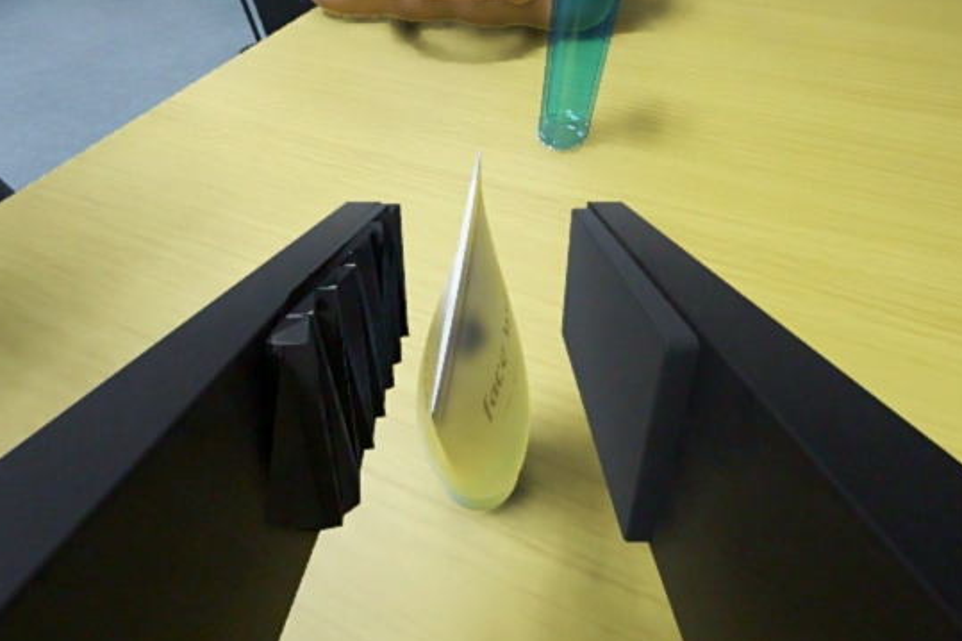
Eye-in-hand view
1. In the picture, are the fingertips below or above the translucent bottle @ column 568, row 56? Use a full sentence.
The fingertips appear below the translucent bottle @ column 568, row 56 in the picture.
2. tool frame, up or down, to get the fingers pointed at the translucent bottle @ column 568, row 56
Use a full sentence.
To aim directly at the translucent bottle @ column 568, row 56, the end effector must shift, in its own frame, up.
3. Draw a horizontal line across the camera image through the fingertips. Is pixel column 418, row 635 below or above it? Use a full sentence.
Pixel column 418, row 635 appears below the fingertips in the camera image.
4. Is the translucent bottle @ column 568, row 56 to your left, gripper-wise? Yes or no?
no
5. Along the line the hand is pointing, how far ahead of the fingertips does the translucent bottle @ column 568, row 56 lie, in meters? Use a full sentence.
To be level with the translucent bottle @ column 568, row 56, the gripper must still advance 0.195 meters.
